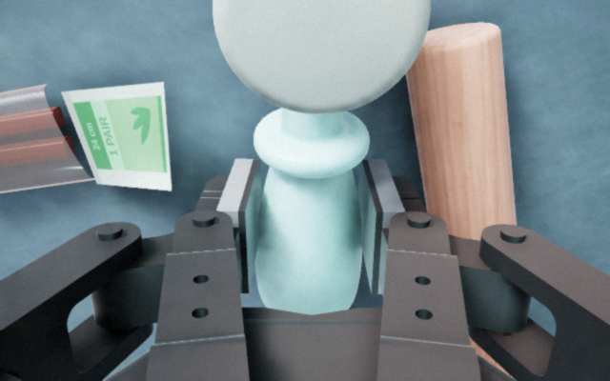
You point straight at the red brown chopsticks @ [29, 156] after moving 0.083 m left and 0.009 m up.
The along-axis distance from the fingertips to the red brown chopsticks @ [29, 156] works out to 0.011 m.
